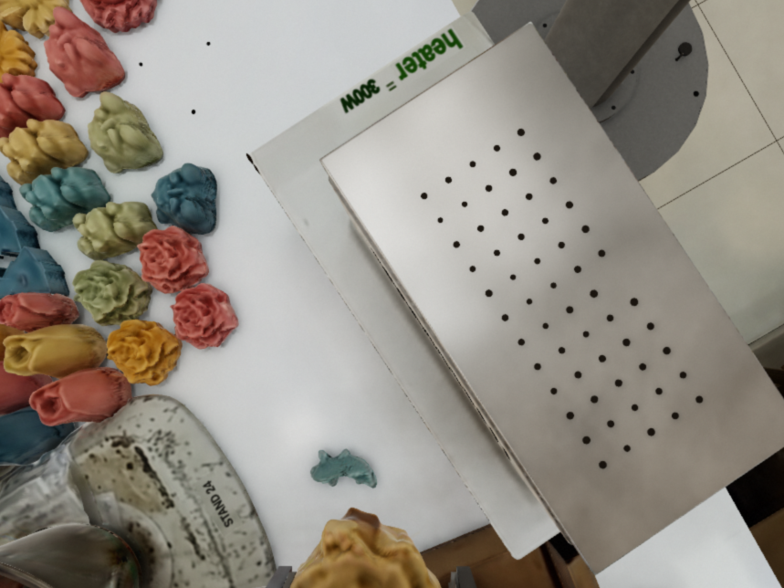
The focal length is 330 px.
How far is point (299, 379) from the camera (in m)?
0.26
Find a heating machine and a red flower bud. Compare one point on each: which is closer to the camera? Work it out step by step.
Heating machine: pixel (414, 204), depth ≈ 11.4 cm
Red flower bud: pixel (57, 401), depth ≈ 22.0 cm
Comparison: 11.4 < 22.0
Closer to the camera: heating machine
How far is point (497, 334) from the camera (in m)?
0.11
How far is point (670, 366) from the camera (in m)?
0.11
